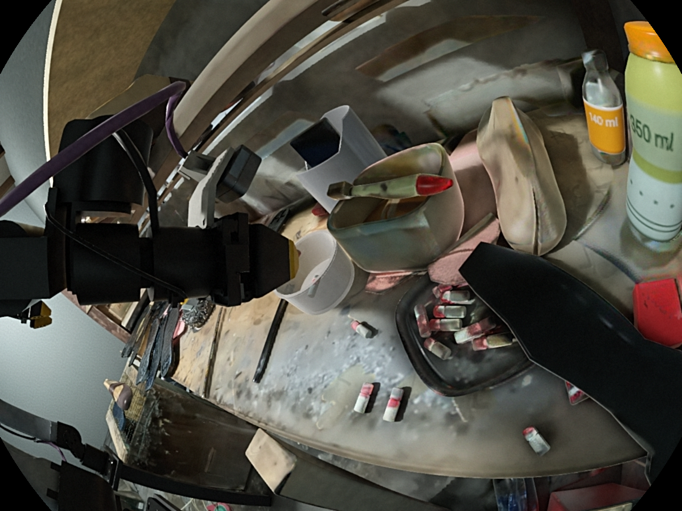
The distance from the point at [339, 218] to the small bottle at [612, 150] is 29.9 cm.
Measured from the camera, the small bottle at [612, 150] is 14.6 cm away.
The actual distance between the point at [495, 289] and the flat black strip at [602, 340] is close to 8.1 cm.
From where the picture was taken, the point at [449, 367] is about 15.4 cm away.
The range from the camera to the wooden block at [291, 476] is 17.5 cm.
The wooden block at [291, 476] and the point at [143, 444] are 68.5 cm apart.
